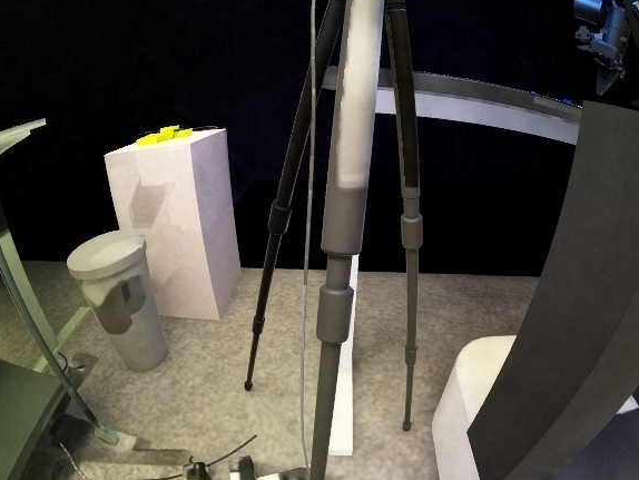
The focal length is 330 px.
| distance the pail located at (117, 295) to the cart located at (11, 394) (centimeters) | 43.6 |
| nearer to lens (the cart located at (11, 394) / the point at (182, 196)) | cart located at (11, 394) |
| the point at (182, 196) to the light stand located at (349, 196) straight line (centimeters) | 90.9 |
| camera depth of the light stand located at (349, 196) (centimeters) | 26.5 |
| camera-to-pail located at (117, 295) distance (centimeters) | 81.9 |
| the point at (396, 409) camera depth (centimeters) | 86.4 |
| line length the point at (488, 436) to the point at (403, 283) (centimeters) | 109.9 |
